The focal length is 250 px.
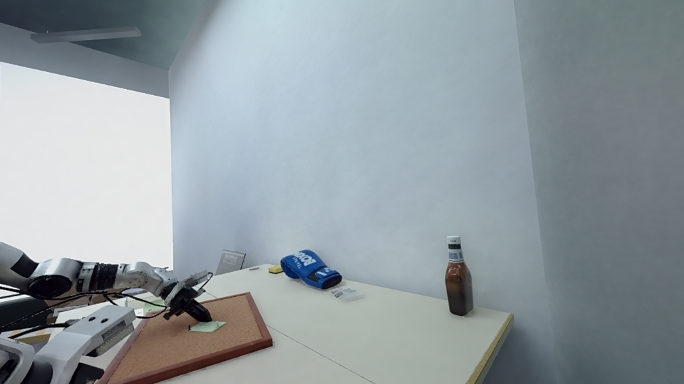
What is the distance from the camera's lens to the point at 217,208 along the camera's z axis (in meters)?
2.016

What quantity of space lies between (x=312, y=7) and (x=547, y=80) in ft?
3.518

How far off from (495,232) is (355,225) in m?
0.483

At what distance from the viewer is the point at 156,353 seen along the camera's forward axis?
51.8 centimetres

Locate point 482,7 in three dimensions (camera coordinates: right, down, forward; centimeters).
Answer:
(37.7, -49.8, 66.2)

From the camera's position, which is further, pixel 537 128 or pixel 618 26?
pixel 537 128

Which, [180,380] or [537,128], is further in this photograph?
[537,128]

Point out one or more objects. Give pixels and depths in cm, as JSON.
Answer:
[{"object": "brown sauce bottle", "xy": [459, 285], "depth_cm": 60.3}, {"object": "blue boxing glove", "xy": [318, 272], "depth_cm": 93.3}, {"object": "clear plastic case", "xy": [352, 293], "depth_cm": 80.0}]

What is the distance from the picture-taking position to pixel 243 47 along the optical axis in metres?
1.686

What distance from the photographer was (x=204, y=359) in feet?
1.574

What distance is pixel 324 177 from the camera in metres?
1.102

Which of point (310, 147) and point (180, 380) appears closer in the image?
point (180, 380)

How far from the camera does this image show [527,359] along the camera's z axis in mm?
595

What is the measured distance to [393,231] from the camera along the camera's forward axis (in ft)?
2.809

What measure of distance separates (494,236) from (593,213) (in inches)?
8.62

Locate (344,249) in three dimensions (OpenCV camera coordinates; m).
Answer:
(0.007, 0.237, 1.020)

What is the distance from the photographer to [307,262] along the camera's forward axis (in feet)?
3.317

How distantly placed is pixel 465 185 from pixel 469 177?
0.026m
